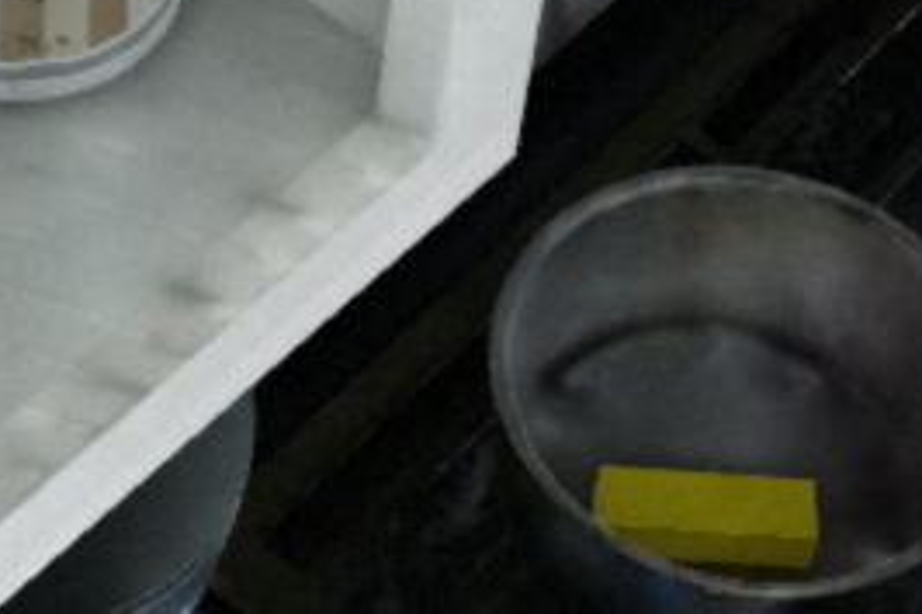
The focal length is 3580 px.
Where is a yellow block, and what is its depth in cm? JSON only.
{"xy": [708, 504], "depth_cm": 136.9}
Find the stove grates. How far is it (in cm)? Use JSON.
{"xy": [636, 143], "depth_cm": 152.7}
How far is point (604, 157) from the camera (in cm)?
152.2
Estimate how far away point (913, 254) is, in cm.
136.9
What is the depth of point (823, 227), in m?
1.395
